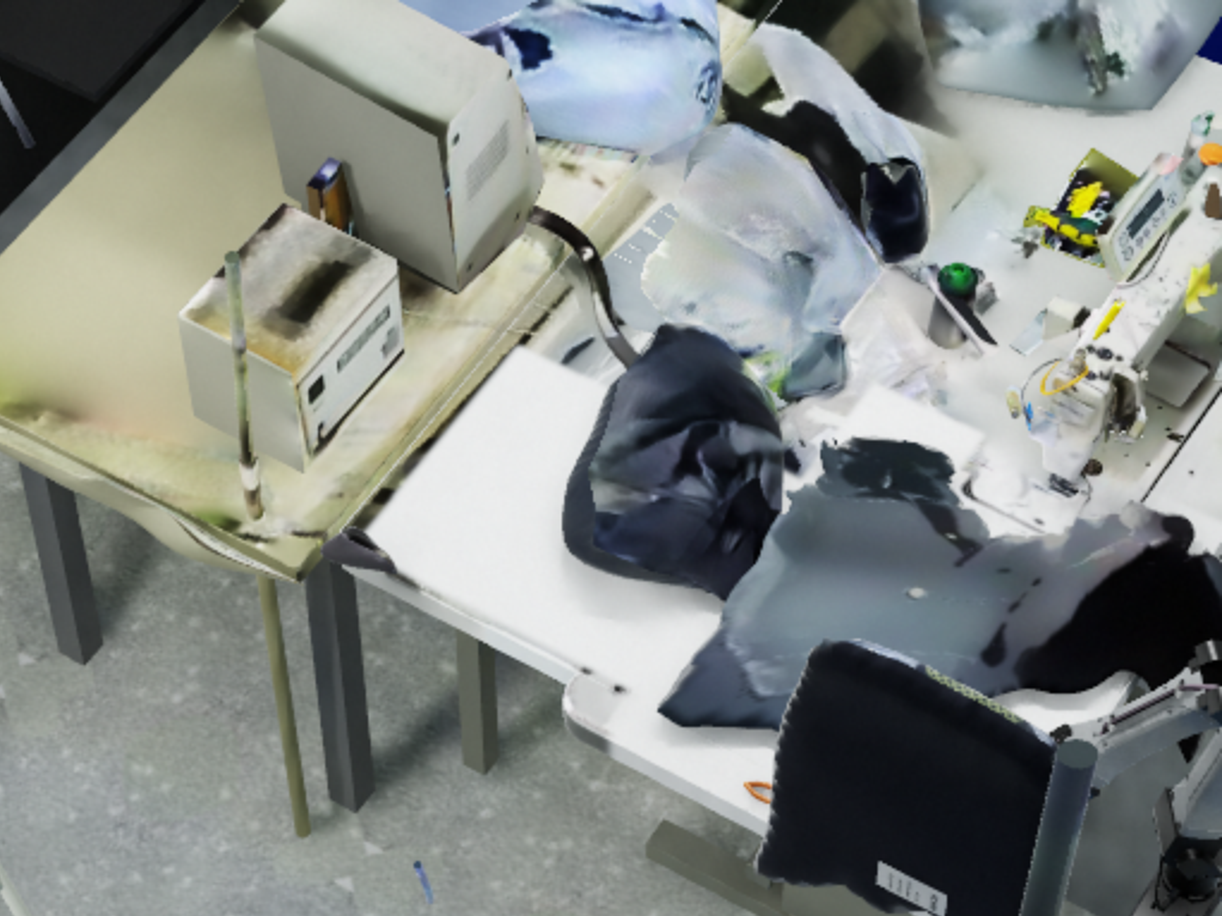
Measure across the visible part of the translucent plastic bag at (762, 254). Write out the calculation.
Actual size ≈ 27.4 cm
Endpoints: (720, 332), (813, 161)
Size in pixels = √((813 - 720)² + (332 - 161)²) = 195 px
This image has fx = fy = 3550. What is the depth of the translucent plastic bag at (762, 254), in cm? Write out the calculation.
Depth = focal length × actual size / size in pixels = 3550 × 27.4 / 195 = 498.8 cm
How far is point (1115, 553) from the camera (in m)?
4.433
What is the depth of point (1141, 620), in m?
4.375
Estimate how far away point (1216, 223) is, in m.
4.486
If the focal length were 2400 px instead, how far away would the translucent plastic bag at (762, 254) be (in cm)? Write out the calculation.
Depth = focal length × actual size / size in pixels = 2400 × 27.4 / 195 = 337.2 cm
